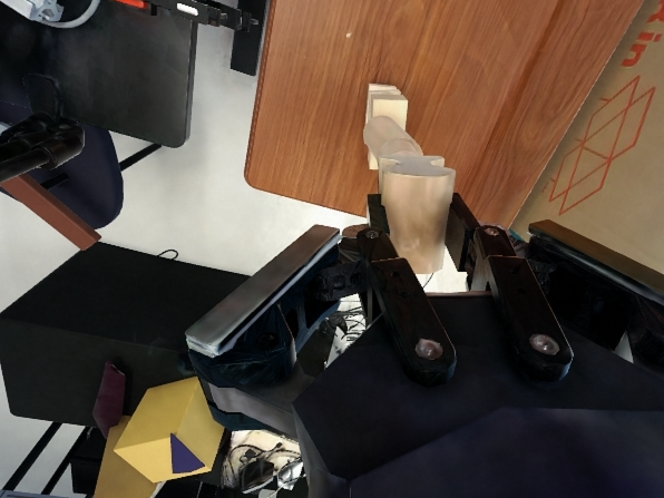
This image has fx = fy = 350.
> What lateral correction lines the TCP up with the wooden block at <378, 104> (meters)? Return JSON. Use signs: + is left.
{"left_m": 0.006}
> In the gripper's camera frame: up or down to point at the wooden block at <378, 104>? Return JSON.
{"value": "up"}
